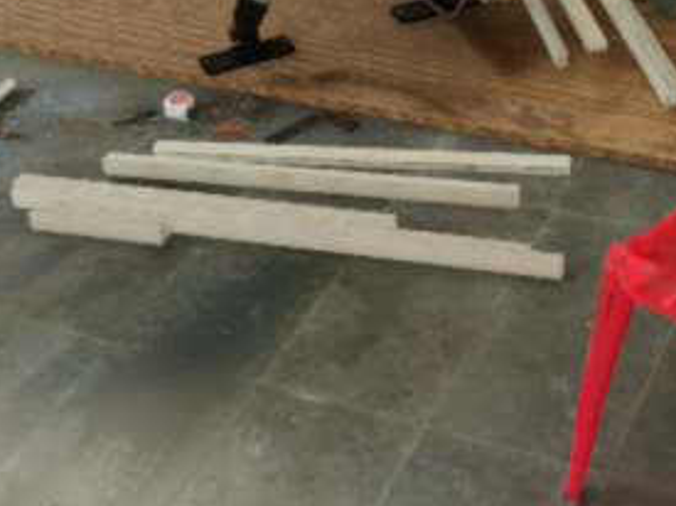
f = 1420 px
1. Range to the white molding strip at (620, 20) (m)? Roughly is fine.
3.0
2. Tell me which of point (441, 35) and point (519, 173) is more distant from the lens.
point (441, 35)
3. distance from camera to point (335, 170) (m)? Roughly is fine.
2.6
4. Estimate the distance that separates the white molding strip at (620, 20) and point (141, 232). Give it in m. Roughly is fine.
1.1
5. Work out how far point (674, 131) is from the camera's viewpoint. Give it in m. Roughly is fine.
2.7
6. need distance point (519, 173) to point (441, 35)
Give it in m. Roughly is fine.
0.5
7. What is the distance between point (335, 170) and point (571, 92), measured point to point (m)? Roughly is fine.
0.5
